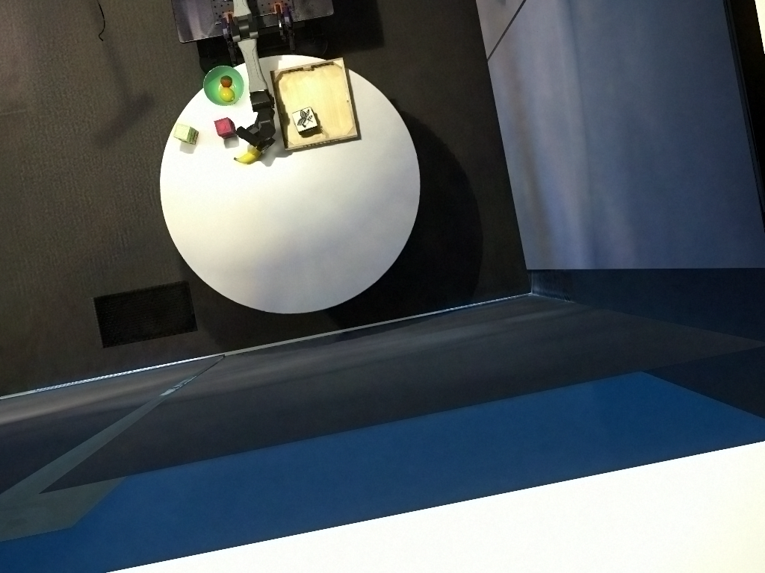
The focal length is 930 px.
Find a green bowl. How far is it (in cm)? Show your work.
Pixel: (220, 71)
Edges: (209, 71), (238, 100)
Span in pixels = sqrt((238 - 209)^2 + (100 - 71)^2) = 41 px
Physical span ≈ 14.8 cm
Depth = focal length * physical span / span in pixels = 930 * 14.8 / 41 = 335.7 cm
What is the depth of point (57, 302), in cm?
429.7
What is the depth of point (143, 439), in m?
2.15
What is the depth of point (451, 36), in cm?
430.5
